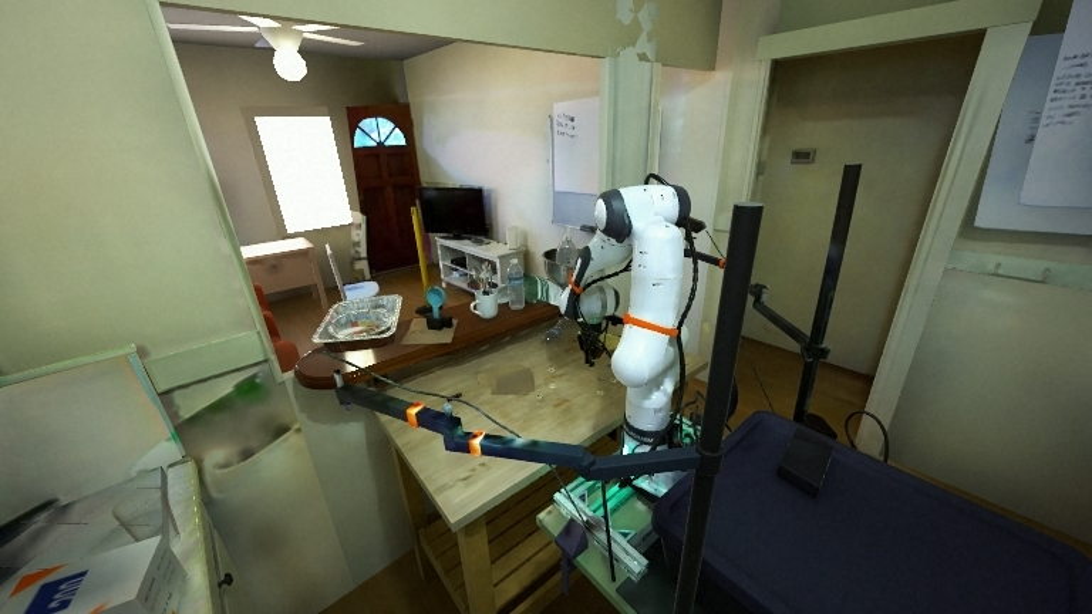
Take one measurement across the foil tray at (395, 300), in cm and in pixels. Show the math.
Real span: about 25.9 cm
Edges: (317, 329), (397, 319)
Span in the image = sqrt((397 - 317)^2 + (329 - 319)^2) = 81 px
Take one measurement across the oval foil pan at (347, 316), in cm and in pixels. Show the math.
Real span: about 21.6 cm
Edges: (329, 326), (393, 320)
Span in the image = sqrt((393 - 329)^2 + (326 - 320)^2) = 64 px
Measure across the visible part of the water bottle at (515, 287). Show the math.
Real span: about 18.2 cm
Edges: (514, 264), (517, 309)
Span in the image = sqrt((517 - 514)^2 + (309 - 264)^2) = 45 px
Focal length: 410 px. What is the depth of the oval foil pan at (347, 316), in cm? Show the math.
Depth = focal length * real span / span in the image = 410 * 21.6 / 64 = 138.4 cm
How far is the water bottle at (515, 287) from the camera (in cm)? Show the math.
Depth = focal length * real span / span in the image = 410 * 18.2 / 45 = 165.8 cm
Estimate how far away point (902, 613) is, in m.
0.621
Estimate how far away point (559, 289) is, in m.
1.728
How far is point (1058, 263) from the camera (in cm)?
160.7
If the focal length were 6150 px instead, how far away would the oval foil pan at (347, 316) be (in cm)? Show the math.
Depth = focal length * real span / span in the image = 6150 * 21.6 / 64 = 2075.6 cm
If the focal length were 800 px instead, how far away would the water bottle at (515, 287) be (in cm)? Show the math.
Depth = focal length * real span / span in the image = 800 * 18.2 / 45 = 323.6 cm
